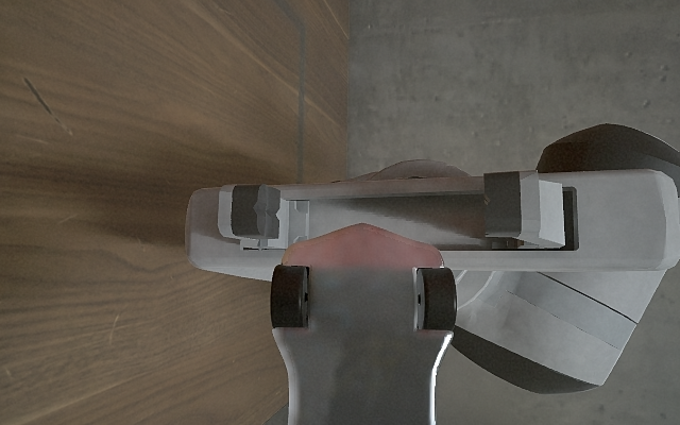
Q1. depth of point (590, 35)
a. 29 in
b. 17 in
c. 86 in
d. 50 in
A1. a

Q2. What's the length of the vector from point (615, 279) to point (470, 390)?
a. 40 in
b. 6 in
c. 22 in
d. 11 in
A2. c

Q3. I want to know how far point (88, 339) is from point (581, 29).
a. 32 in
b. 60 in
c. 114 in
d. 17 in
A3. a

